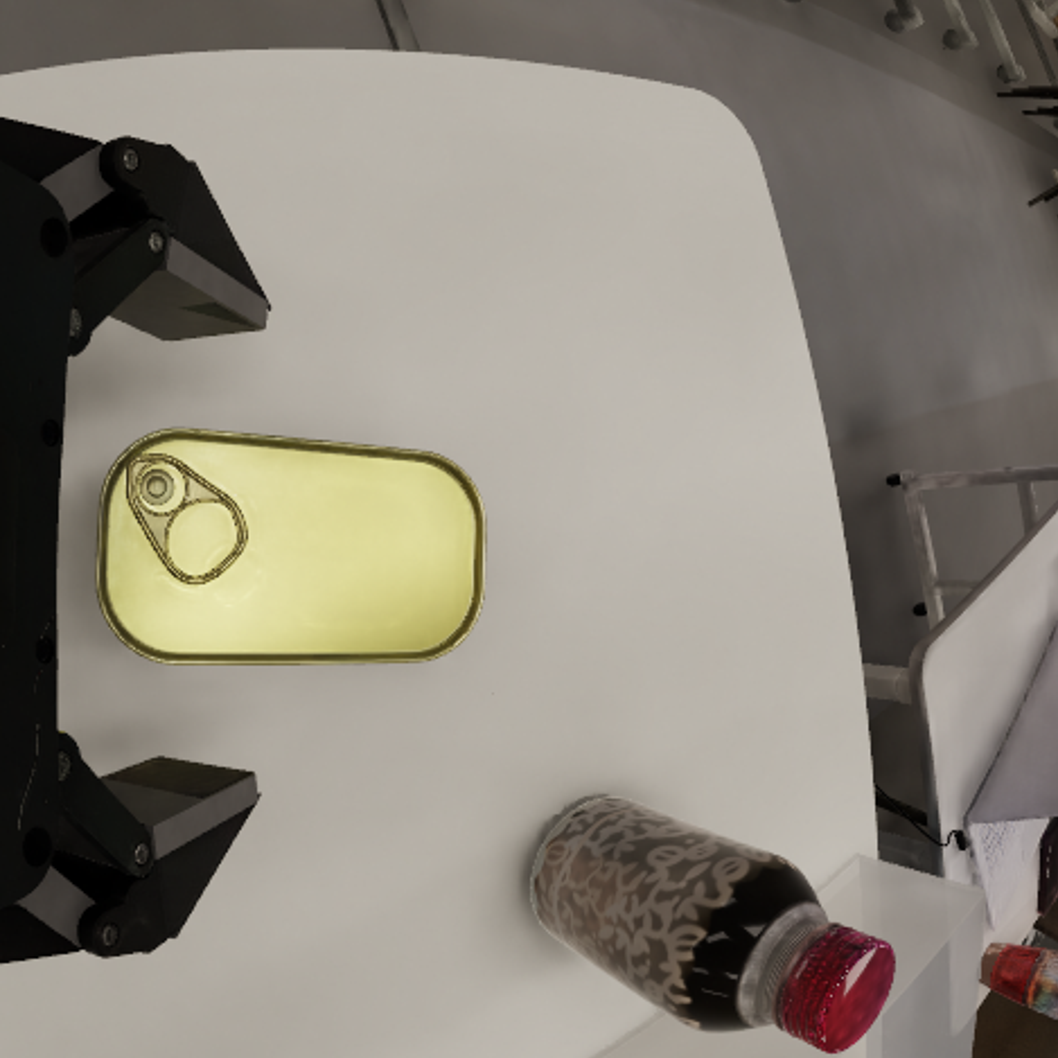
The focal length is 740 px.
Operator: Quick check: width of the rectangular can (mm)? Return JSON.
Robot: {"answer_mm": 57}
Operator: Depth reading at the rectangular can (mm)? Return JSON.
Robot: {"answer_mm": 174}
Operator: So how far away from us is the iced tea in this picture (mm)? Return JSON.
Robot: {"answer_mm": 670}
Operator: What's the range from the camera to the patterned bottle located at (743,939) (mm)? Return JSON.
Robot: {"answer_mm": 190}
